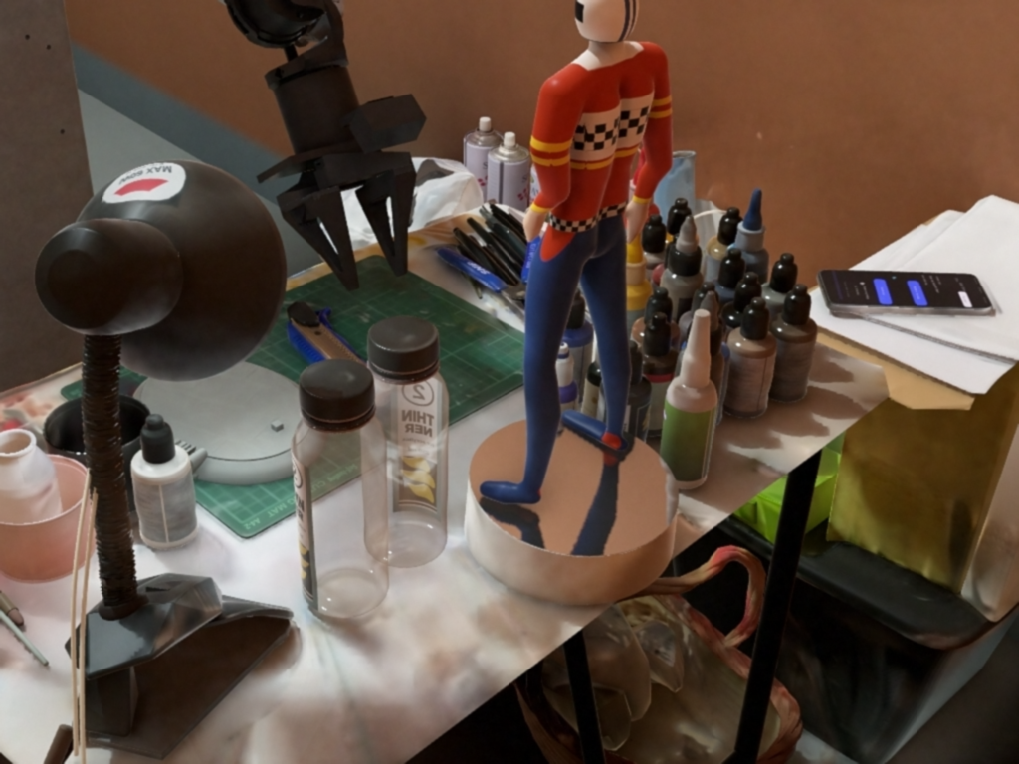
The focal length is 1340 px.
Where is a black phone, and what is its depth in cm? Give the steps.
Position in the image: (895, 296)
Edges: (819, 290), (987, 295)
Size in the image = sqrt((987 - 819)**2 + (295 - 290)**2) = 168 px
Physical size ~ 16.7 cm
Distance from the camera = focal length * physical size / size in the image = 1340 * 16.7 / 168 = 133.2 cm
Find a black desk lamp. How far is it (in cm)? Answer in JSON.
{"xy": [186, 286], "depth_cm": 62.3}
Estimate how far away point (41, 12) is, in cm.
109.8
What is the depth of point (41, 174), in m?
1.160
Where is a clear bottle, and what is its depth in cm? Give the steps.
Position in the image: (336, 501)
Edges: (295, 513), (388, 510)
Size in the image = sqrt((388 - 295)**2 + (513 - 510)**2) = 93 px
Physical size ~ 5.1 cm
Distance from the camera = focal length * physical size / size in the image = 1340 * 5.1 / 93 = 73.5 cm
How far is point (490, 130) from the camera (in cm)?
209.6
